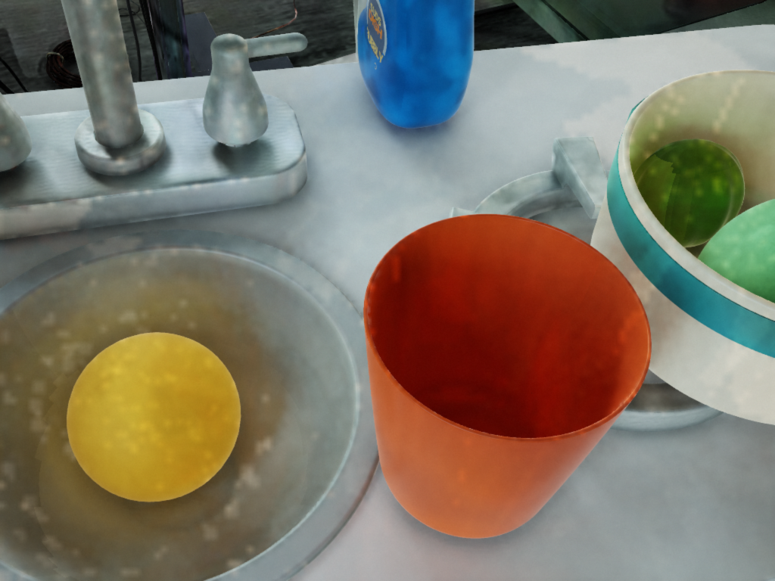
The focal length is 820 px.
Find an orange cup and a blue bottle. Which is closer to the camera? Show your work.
Orange cup: pixel (492, 352), depth ≈ 28.4 cm
Blue bottle: pixel (434, 48), depth ≈ 36.1 cm
Depths: 28.4 < 36.1
Closer: orange cup
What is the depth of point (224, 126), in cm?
34.4
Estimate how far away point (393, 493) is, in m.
0.26
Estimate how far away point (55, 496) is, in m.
0.32
